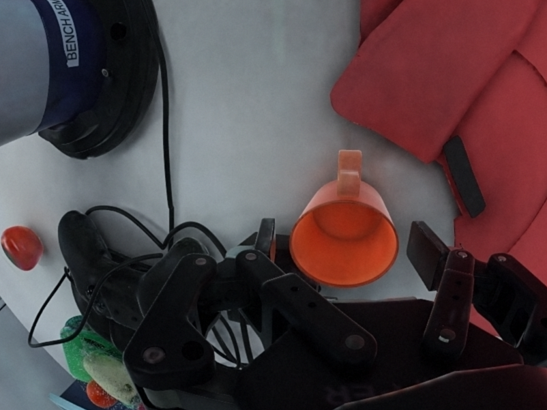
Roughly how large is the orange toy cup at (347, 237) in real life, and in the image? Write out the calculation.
Real size ≈ 6.2 cm
Edges: (320, 283), (376, 190)
Size in pixels = √((376 − 320)² + (283 − 190)²) = 109 px
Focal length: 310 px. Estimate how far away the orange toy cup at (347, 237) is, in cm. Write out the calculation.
Distance from the camera = focal length × real size ÷ size in pixels = 310 × 6.2 ÷ 109 = 17.6 cm
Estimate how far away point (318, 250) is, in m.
0.186
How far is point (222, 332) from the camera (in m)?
0.273
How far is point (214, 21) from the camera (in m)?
0.164
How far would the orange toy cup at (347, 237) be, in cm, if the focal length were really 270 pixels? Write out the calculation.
Distance from the camera = focal length × real size ÷ size in pixels = 270 × 6.2 ÷ 109 = 15.4 cm
